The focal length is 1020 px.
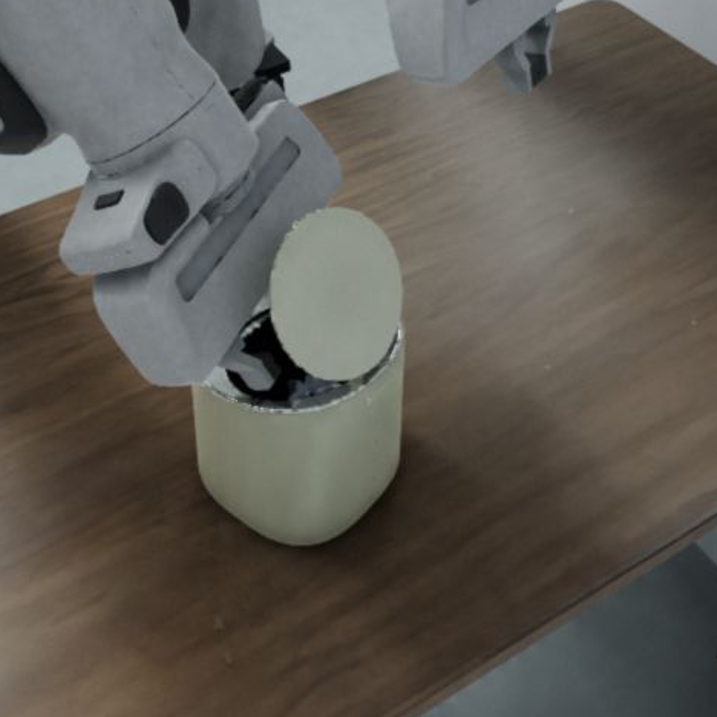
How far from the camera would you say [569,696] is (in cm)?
141.9

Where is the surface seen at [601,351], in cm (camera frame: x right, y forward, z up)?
(19.8, 83.0, 0.6)

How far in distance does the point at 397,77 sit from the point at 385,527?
55.9cm

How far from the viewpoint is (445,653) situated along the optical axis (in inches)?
26.34

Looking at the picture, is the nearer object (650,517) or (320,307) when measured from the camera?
(320,307)

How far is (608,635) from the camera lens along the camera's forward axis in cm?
147.4

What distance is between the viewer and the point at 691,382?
80.8 centimetres

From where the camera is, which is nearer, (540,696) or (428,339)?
(428,339)

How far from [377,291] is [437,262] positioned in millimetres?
300

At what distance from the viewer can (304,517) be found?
0.692 meters

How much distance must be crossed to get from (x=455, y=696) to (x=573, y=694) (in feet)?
0.525

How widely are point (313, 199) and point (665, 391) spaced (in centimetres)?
33.9

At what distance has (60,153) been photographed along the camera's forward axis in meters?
2.218

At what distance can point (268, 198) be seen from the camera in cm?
60.8

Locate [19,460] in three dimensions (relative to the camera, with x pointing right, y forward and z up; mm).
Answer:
(-255, 773, -76)

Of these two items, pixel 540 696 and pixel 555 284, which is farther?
pixel 540 696

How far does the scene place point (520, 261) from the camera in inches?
35.45
